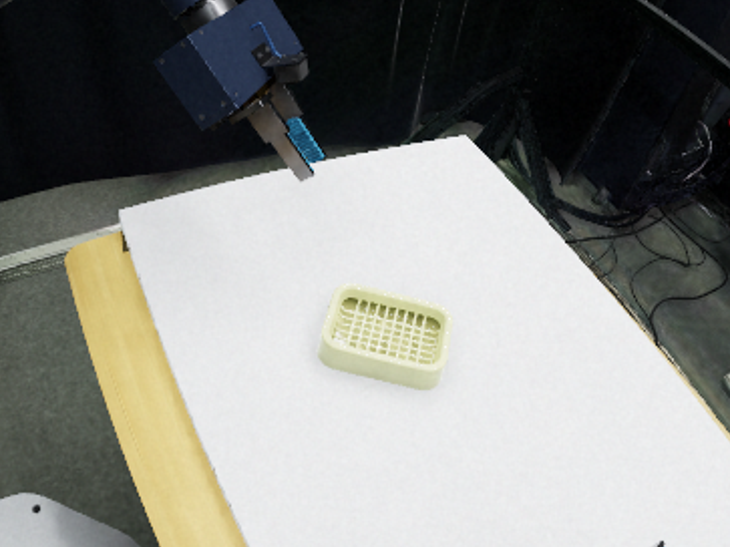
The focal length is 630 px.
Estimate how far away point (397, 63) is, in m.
1.73
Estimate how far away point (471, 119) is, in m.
2.12
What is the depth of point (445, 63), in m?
1.88
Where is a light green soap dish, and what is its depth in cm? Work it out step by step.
Position in the image: (350, 365)
Endpoints: (324, 320), (448, 351)
Apparent size = √((448 - 324)² + (351 - 320)²) = 128 px
Actual size ≈ 12.1 cm
Distance from the camera = focal length × actual size / apparent size = 630 × 12.1 / 128 = 59.6 cm
